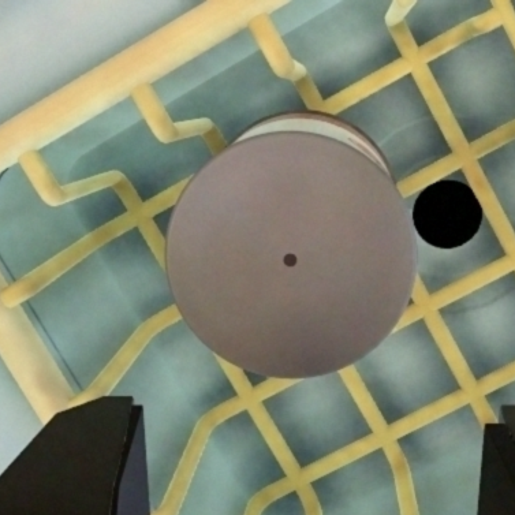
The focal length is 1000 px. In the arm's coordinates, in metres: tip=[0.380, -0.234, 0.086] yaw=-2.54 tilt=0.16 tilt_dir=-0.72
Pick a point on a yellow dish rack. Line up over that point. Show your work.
Yellow dish rack: at (59, 116)
Spot straight below the gripper: (320, 316)
Offset right in the image ≈ -0.048 m
Offset up in the image ≈ 0.052 m
Image right, in the arm's axes = (cos(yaw), sin(yaw)) = (cos(-2.54), sin(-2.54)) = (-0.824, -0.566)
Image up, in the arm's axes = (-sin(yaw), cos(yaw)) = (0.566, -0.824)
Move = offset right × image right + offset up × image up = -0.048 × (-0.824, -0.566) + 0.052 × (0.566, -0.824) = (0.069, -0.016) m
Target = tip + move = (0.380, -0.234) + (0.069, -0.016) = (0.449, -0.250) m
Length of the move = √(0.069² + (-0.016)²) = 0.071 m
Lined up to begin with (within 0.02 m)? 0.071 ≥ 0.02, so no
